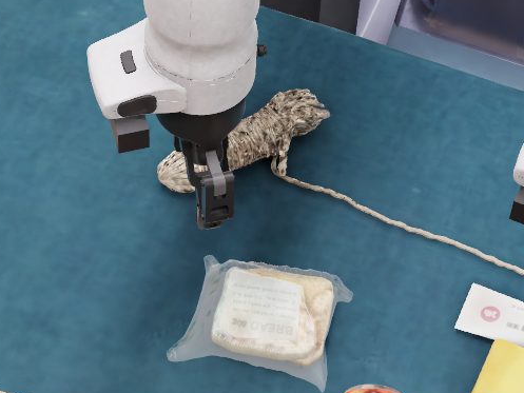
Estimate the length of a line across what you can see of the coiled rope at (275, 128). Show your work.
Real size ≈ 9.6 cm
Edge pixels: (249, 164), (306, 88)
Apparent size = √((306 − 249)² + (164 − 88)²) = 95 px
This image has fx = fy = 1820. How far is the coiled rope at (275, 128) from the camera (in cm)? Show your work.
Distance = focal length × real size / apparent size = 1820 × 9.6 / 95 = 183.9 cm
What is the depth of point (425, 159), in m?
1.79
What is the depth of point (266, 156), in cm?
177.6
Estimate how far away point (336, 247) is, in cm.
173.4
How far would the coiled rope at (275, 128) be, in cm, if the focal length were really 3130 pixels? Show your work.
Distance = focal length × real size / apparent size = 3130 × 9.6 / 95 = 316.3 cm
